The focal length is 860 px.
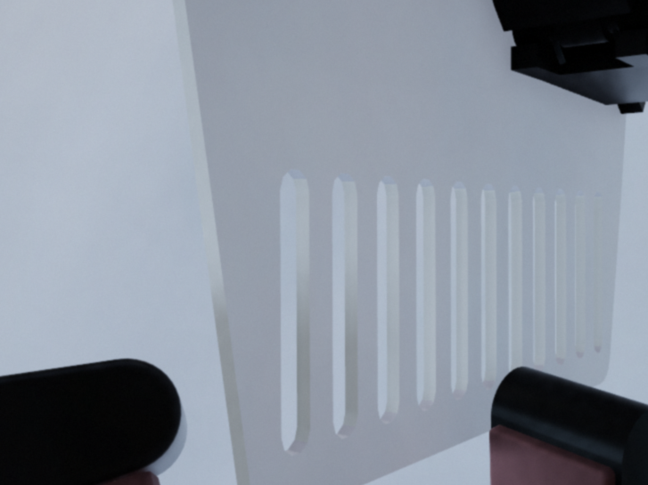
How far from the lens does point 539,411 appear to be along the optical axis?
142 millimetres

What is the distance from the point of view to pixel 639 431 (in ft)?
0.432

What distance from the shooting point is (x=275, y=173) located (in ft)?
0.399

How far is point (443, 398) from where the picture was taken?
0.522 feet

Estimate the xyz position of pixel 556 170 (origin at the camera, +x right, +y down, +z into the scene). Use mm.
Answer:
(54, -17, 199)

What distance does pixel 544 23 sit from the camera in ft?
0.551

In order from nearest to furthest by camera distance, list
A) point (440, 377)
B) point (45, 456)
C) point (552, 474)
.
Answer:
point (45, 456) < point (552, 474) < point (440, 377)

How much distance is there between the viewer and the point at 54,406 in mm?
118

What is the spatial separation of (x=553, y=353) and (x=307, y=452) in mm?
90

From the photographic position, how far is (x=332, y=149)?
5.19 inches

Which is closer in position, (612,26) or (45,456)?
(45,456)

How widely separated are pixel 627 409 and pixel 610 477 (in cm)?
1.1

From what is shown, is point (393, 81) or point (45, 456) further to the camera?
point (393, 81)

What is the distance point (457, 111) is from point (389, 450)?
0.064 metres

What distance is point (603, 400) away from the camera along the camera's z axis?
0.449ft

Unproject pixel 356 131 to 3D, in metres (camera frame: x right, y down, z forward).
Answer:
(0.005, -0.018, 0.137)

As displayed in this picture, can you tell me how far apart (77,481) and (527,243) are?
11.0 centimetres
